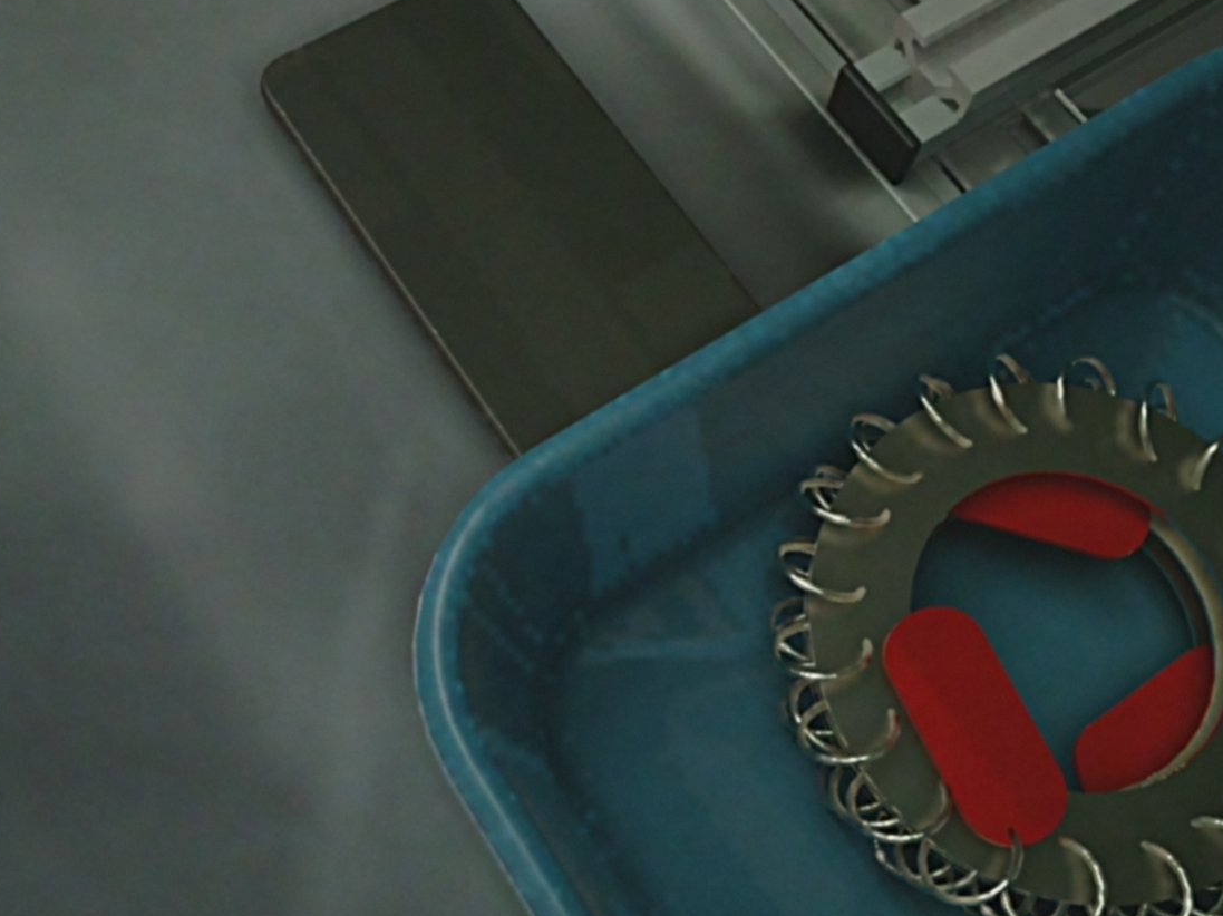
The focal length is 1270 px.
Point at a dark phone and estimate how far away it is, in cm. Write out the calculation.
Pixel: (472, 205)
Edge pixels: (383, 278), (613, 120)
Size in pixels = sqrt((613 - 383)^2 + (278 - 120)^2) = 279 px
True size: about 7.4 cm
Depth = focal length * true size / size in pixels = 1270 * 7.4 / 279 = 33.7 cm
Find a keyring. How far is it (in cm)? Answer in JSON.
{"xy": [1003, 817], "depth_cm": 24.5}
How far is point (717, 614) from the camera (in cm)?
29.1
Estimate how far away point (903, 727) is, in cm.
25.2
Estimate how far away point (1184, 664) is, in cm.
28.0
